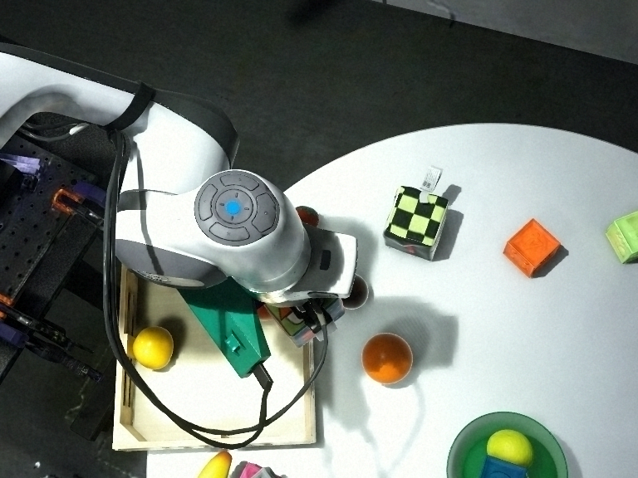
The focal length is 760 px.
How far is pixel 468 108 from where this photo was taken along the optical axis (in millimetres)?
2033

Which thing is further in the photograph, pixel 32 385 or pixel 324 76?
pixel 324 76

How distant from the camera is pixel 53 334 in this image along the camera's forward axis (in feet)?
3.84

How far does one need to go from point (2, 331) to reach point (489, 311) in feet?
2.31

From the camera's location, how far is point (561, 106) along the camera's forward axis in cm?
200.3

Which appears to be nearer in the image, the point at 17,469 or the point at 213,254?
the point at 213,254

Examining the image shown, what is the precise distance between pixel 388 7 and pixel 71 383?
4.363 ft

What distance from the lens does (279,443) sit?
1072mm

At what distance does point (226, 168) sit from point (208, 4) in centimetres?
162.7

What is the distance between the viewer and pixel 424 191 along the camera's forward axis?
3.628 ft

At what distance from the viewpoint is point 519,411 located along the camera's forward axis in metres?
1.08

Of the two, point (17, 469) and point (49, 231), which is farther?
point (17, 469)

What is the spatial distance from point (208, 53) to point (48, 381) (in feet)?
3.27

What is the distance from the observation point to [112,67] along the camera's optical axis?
220.5 cm

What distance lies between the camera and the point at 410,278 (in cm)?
115.3

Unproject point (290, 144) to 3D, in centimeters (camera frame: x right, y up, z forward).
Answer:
(-7.7, 25.4, 206.2)

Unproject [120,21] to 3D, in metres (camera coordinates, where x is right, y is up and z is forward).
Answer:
(-0.586, 0.640, 2.251)
